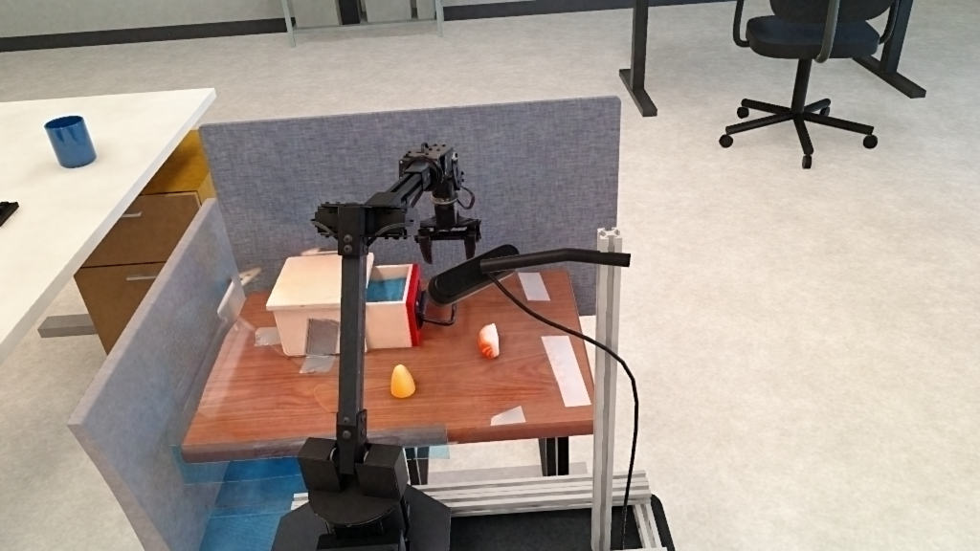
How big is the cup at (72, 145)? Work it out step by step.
Real size ≈ 12.4 cm
Endpoints: (61, 116), (80, 167)
Size in pixels = √((80 - 61)² + (167 - 116)²) = 54 px
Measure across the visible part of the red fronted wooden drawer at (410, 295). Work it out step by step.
Real size ≈ 13.7 cm
Endpoints: (409, 264), (412, 346)
Size in pixels = √((412 - 409)² + (346 - 264)²) = 82 px
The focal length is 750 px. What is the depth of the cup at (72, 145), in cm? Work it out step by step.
Depth = focal length × real size / size in pixels = 750 × 12.4 / 54 = 172.2 cm
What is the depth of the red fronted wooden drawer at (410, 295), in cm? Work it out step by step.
Depth = focal length × real size / size in pixels = 750 × 13.7 / 82 = 125.3 cm
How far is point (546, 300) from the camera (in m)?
1.26
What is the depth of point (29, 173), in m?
1.66
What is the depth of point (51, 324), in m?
2.38
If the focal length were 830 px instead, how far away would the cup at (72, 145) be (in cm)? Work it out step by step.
Depth = focal length × real size / size in pixels = 830 × 12.4 / 54 = 190.6 cm
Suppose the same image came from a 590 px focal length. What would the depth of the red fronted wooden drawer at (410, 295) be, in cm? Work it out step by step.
Depth = focal length × real size / size in pixels = 590 × 13.7 / 82 = 98.6 cm
